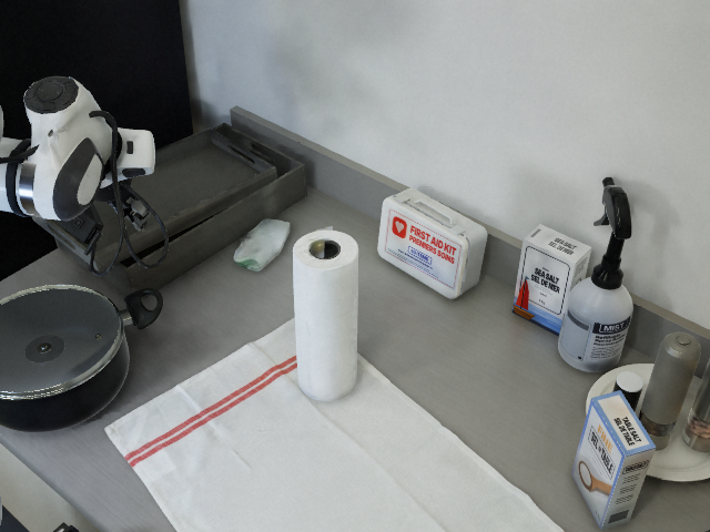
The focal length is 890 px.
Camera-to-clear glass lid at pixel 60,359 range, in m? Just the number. 1.36
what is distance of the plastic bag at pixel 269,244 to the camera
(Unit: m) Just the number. 1.69
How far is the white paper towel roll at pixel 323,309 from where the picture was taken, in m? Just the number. 1.27
